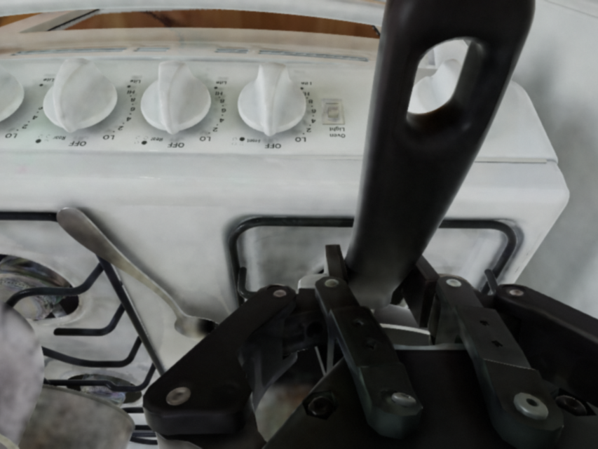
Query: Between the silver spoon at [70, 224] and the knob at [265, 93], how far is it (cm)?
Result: 17cm
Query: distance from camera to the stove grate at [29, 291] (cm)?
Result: 27cm
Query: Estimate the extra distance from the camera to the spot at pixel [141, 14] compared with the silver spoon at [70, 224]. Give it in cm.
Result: 26cm
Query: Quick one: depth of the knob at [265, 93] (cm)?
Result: 24cm
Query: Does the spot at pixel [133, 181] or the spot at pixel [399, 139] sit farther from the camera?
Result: the spot at pixel [133, 181]
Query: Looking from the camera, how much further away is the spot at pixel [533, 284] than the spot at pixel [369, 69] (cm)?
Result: 9cm
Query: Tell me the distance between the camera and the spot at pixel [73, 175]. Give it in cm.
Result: 24cm
